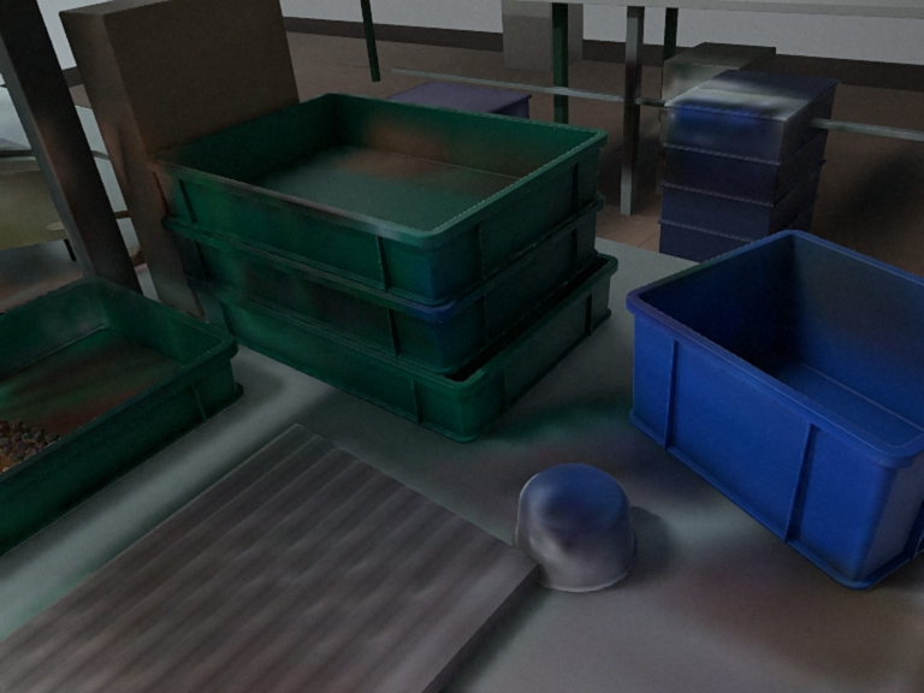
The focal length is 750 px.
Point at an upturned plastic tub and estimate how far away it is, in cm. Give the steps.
Position in the image: (596, 519)
Endpoints: (574, 463), (574, 593)
Span in the image = 593 - 463 = 130 px
True span ≈ 8.1 cm
Distance from the camera = focal length · true span / span in the image = 750 · 8.1 / 130 = 46.7 cm
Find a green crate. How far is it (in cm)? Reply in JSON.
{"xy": [102, 455], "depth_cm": 57.9}
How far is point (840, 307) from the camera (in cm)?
58.4
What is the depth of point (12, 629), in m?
0.478
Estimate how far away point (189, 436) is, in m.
0.629
